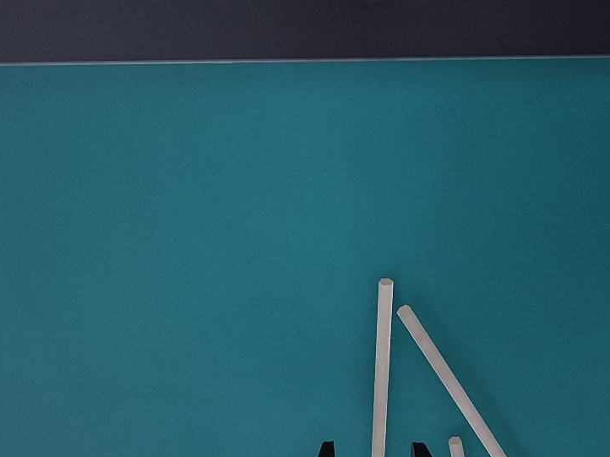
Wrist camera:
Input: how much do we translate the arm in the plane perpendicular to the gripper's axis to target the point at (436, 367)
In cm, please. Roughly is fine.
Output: right by 1 cm, up by 1 cm
